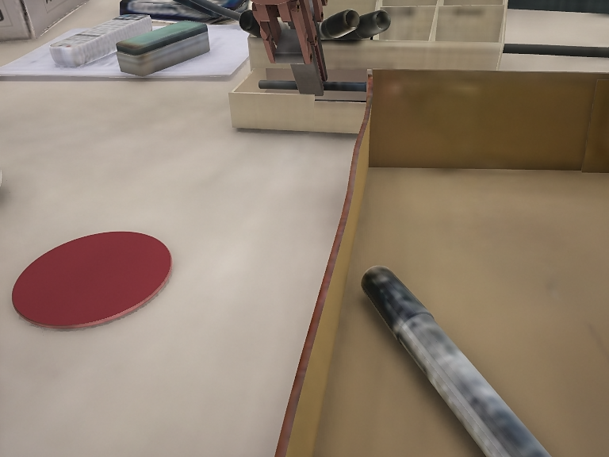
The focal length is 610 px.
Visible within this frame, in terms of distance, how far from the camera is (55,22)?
2.951 feet

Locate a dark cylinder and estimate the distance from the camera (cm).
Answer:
(340, 21), 49.9 cm

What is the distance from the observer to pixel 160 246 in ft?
1.239

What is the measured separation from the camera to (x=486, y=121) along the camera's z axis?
16.47 inches

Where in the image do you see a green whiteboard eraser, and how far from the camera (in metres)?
(167,53), 0.674 metres

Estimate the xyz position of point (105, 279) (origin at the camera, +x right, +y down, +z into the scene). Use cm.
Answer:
(-11.5, 2.9, 35.2)

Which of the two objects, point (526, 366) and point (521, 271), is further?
point (521, 271)

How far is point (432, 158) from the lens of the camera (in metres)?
0.435

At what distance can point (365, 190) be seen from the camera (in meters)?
0.417

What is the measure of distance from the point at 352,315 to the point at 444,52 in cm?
28.9

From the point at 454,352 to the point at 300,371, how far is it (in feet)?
0.307

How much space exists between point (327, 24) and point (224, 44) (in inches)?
10.38

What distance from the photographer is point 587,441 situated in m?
0.239

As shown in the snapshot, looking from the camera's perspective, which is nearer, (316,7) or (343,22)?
(316,7)

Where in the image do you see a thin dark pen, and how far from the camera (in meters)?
(351, 84), 0.511 meters

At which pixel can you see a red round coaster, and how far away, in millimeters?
(98, 275), 356 millimeters

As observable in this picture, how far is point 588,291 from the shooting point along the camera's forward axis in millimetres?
313

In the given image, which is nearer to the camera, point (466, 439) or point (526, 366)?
point (466, 439)

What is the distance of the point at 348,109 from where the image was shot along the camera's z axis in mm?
489

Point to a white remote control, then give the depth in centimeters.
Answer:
(74, 47), 69.5 centimeters

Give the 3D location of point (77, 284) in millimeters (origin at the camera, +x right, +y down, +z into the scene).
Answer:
(-130, 32, 350)

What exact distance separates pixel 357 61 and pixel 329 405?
34.8cm
